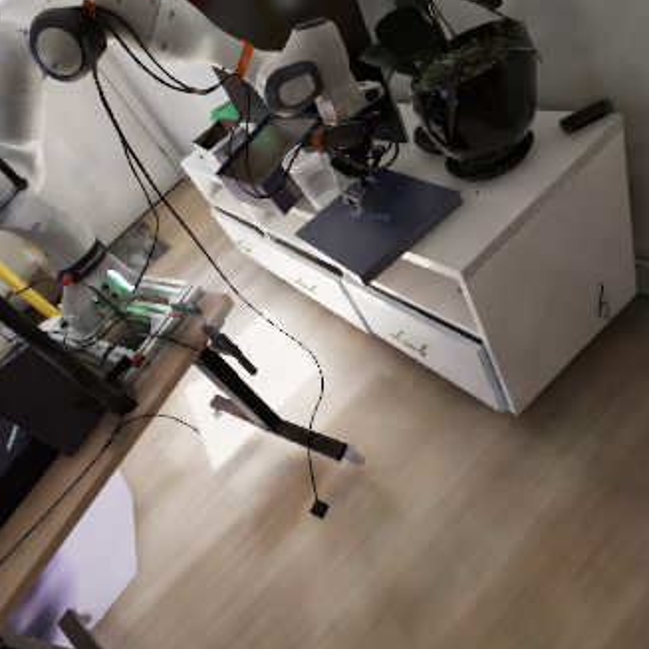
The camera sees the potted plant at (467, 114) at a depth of 1.0 m.
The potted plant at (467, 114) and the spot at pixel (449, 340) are 0.5 m apart.
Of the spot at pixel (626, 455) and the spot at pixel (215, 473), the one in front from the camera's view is the spot at pixel (626, 455).
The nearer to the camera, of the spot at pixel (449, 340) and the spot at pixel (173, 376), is the spot at pixel (173, 376).
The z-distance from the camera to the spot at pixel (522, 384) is 1.2 m.
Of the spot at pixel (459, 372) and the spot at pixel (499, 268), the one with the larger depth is the spot at pixel (459, 372).
